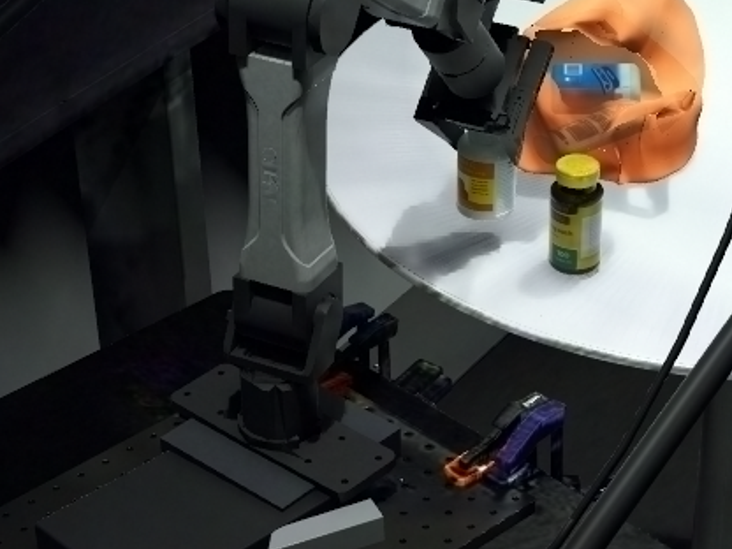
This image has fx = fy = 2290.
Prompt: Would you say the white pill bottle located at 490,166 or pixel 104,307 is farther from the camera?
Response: pixel 104,307

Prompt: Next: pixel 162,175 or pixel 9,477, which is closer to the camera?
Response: pixel 9,477

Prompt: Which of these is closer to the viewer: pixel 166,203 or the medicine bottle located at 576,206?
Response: the medicine bottle located at 576,206

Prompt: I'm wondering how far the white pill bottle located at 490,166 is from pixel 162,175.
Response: 1.05 m

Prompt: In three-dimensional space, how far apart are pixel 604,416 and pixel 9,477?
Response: 1.95 m

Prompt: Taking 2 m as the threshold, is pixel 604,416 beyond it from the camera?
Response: yes

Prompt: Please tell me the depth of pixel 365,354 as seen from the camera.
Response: 2.05 m

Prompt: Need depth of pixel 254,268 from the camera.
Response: 1.80 m

